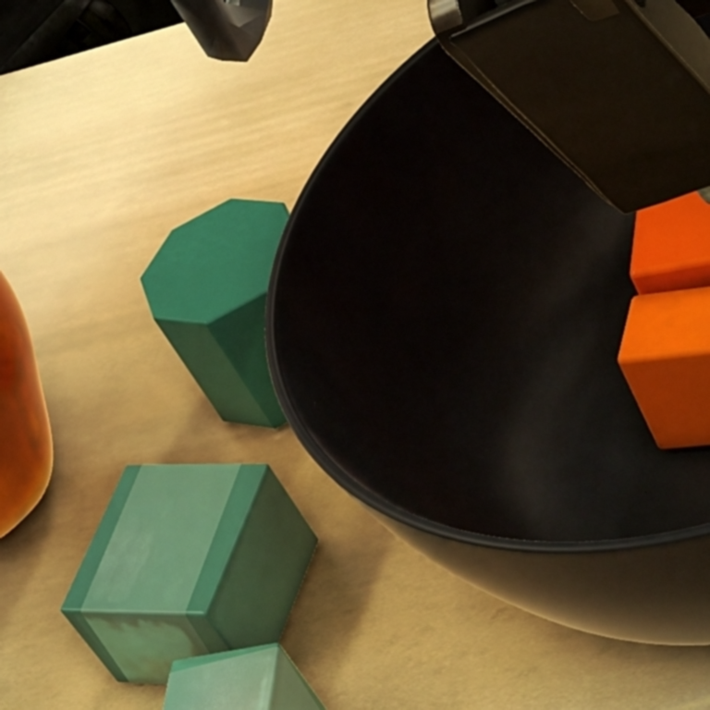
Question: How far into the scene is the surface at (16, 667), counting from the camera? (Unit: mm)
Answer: 556

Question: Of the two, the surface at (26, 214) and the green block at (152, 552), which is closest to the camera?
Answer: green block at (152, 552)

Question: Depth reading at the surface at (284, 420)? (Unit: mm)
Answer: 572

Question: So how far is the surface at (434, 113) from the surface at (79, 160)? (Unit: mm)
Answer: 167

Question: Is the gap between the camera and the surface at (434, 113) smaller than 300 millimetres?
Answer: no

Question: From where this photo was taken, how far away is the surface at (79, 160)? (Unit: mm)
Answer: 679

